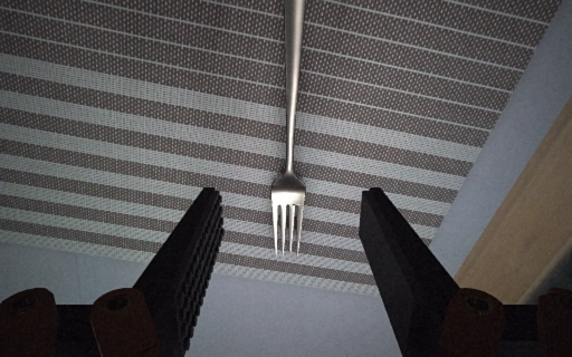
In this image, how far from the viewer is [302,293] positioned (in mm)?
310

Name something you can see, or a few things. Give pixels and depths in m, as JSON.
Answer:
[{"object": "silver metal fork", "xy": [284, 189], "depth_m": 0.249}]

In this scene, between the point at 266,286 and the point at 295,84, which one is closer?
the point at 295,84

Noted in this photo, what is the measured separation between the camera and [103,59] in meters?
0.207

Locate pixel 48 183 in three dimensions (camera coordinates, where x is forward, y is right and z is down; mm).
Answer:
(250, -162, 3)

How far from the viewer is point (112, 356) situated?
62 millimetres

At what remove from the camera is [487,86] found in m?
0.216

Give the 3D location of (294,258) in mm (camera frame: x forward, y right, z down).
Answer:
(285, 7, 62)

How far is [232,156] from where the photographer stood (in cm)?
23.9

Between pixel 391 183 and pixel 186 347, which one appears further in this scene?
pixel 391 183

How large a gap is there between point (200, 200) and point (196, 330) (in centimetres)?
24.7

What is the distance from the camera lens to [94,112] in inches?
8.80

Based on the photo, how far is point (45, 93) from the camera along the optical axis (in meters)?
0.217

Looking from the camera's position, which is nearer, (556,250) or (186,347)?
(186,347)

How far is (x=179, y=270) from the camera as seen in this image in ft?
0.309

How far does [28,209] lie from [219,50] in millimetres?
183

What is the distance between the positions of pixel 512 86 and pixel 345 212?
12.9 centimetres
